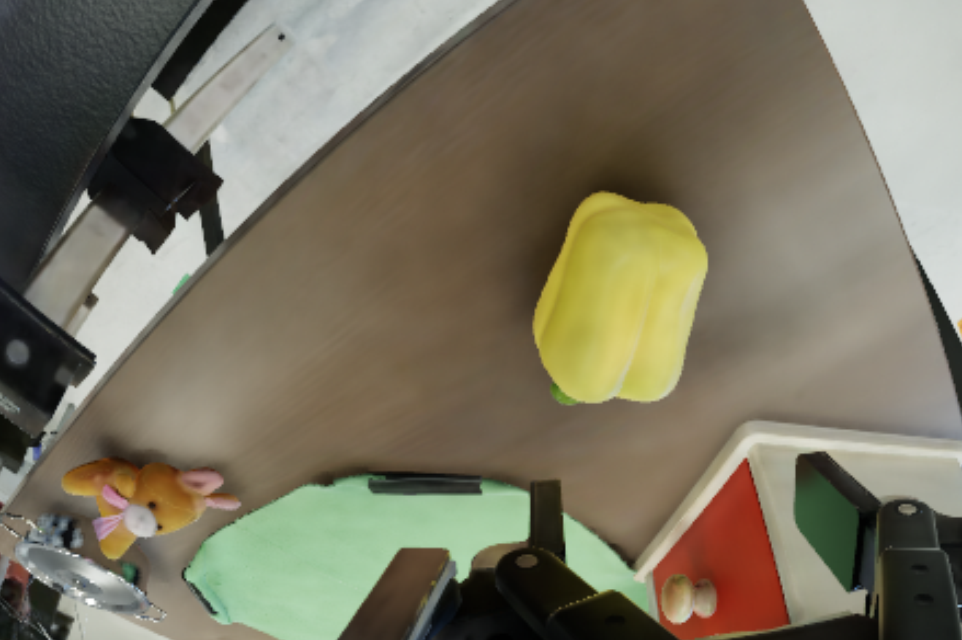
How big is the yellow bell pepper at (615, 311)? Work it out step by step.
True size: about 5.9 cm
Opposite edges: (592, 403), (643, 204)
Size in pixels = sqrt((643 - 592)^2 + (403 - 204)^2) = 205 px
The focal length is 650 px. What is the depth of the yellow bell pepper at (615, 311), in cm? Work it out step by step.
Depth = focal length * true size / size in pixels = 650 * 5.9 / 205 = 18.7 cm
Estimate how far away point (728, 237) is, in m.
0.209
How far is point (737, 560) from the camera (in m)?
0.267
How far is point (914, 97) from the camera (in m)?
0.914
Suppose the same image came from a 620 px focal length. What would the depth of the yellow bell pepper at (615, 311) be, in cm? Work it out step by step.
Depth = focal length * true size / size in pixels = 620 * 5.9 / 205 = 17.8 cm
